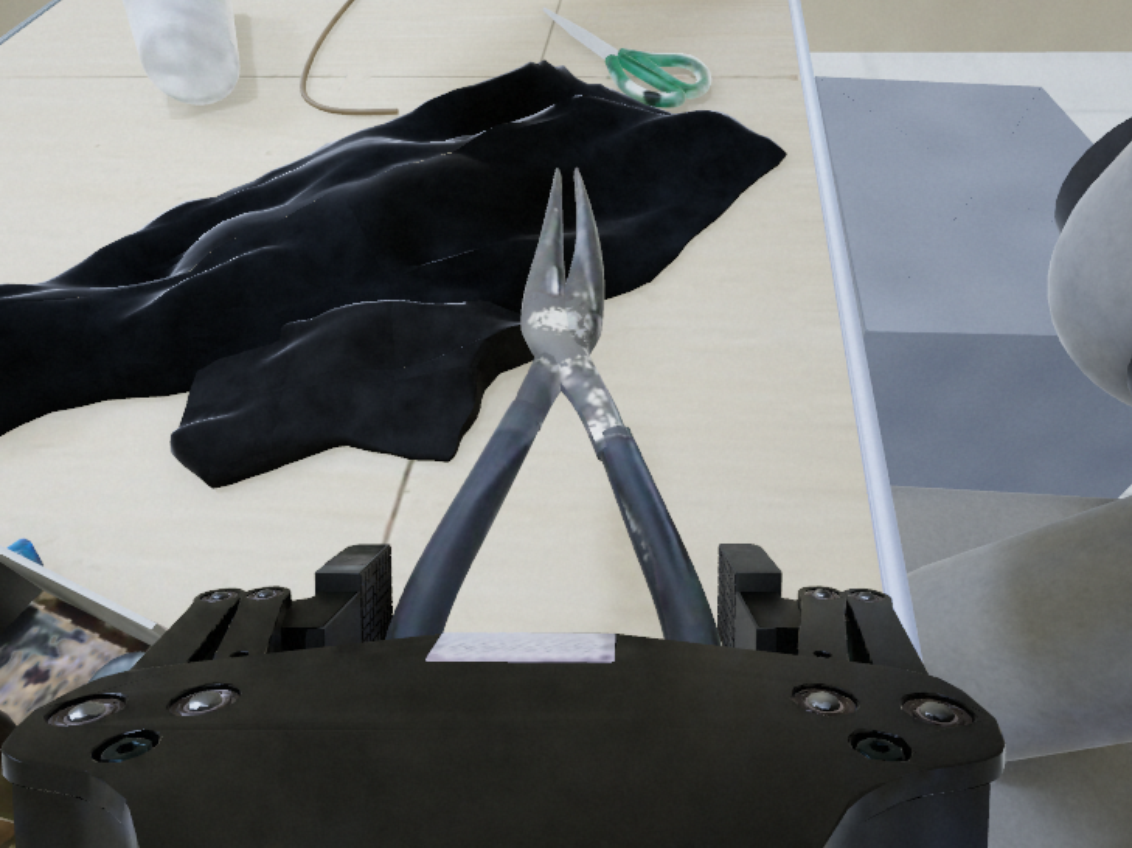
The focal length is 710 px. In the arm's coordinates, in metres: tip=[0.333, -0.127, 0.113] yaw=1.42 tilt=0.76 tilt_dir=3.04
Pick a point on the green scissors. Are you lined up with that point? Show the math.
Green scissors: at (645, 62)
Where the gripper would land if it went straight down: (585, 734)
Error right in the image ≈ 0.033 m
Error up in the image ≈ 0.395 m
Image right, in the arm's axes = (cos(yaw), sin(yaw)) = (cos(1.42), sin(1.42)) = (0.150, 0.989)
Image up, in the arm's axes = (-sin(yaw), cos(yaw)) = (-0.989, 0.150)
Move = error right × image right + error up × image up = 0.033 × (0.150, 0.989) + 0.395 × (-0.989, 0.150) = (-0.386, 0.092) m
New position = tip + move = (0.333, -0.127) + (-0.386, 0.092) = (-0.053, -0.035) m
Distance to move = √((-0.386)² + 0.092²) = 0.397 m
Lined up (within 0.02 m)? 0.397 ≥ 0.02, so no
